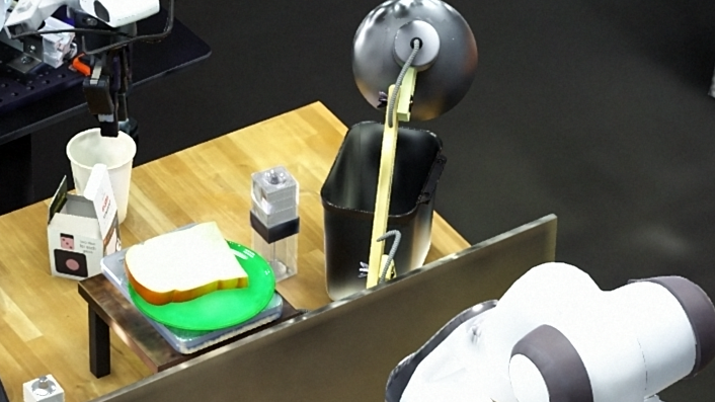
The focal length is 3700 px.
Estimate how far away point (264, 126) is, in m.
5.026
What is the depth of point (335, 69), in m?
6.363
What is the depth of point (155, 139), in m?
6.197
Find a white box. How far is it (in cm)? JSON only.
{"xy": [75, 222], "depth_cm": 470.2}
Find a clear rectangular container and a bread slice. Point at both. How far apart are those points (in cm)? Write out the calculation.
Clear rectangular container: at (267, 185), depth ≈ 467.4 cm
Bread slice: at (189, 251), depth ≈ 448.4 cm
Offset in the image plane ≈ 12.3 cm
Depth offset = 467.4 - 448.4 = 19.0 cm
Total distance = √(offset in the image plane² + depth offset²) = √(12.3² + 19.0²) = 22.6 cm
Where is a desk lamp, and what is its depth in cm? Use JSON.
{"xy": [396, 62], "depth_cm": 440.7}
